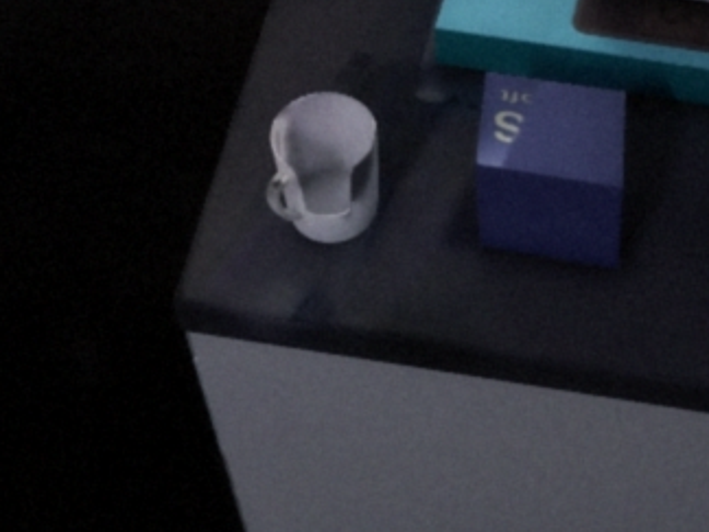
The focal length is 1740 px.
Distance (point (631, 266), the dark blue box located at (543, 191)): 10 centimetres.
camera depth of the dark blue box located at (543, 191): 114 centimetres.
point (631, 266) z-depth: 119 centimetres.
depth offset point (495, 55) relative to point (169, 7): -84 centimetres.
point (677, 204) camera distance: 122 centimetres.
